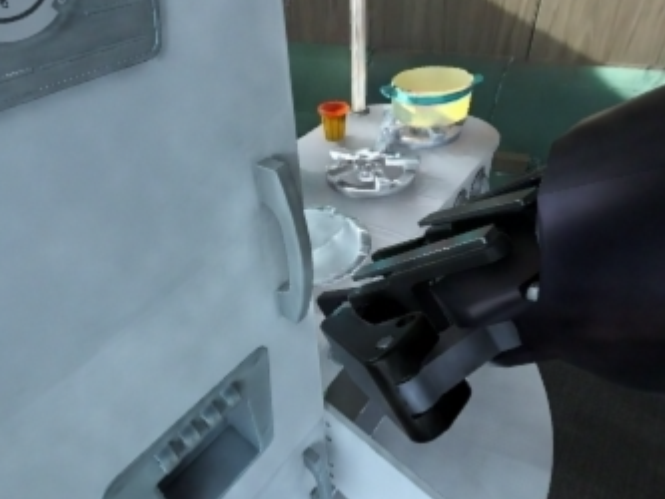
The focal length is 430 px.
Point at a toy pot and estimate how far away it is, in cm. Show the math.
Location: (412, 102)
Edges: (387, 96), (468, 96)
Apparent size = 468 - 387 = 81 px
Physical size ≈ 12.1 cm
Depth = focal length * physical size / apparent size = 430 * 12.1 / 81 = 64.2 cm
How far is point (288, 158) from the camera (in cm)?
26.0
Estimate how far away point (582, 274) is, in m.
0.091
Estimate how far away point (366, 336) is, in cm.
12.6
